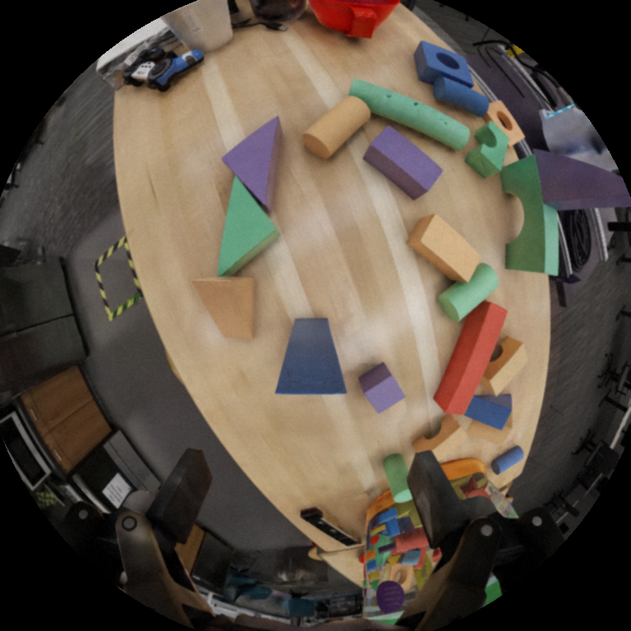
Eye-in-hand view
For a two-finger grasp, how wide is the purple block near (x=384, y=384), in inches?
It measures about 1.4 inches.
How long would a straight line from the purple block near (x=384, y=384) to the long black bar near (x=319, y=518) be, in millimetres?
334 millimetres or so.
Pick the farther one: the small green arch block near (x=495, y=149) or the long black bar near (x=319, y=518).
The long black bar is farther.
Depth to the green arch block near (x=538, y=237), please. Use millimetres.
I'd estimate 172 millimetres.
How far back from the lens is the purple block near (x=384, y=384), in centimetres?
I'd say 23.5 centimetres.
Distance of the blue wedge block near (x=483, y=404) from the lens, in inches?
Somewhere near 10.7 inches.
